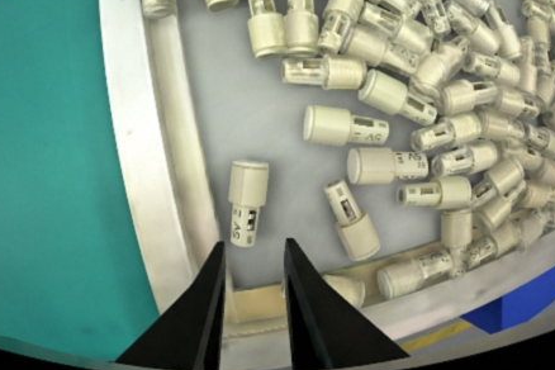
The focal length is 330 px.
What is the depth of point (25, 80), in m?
0.191
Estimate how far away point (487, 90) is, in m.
0.159
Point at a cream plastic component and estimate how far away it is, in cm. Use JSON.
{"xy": [242, 178], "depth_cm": 16.3}
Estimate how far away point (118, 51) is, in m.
0.166
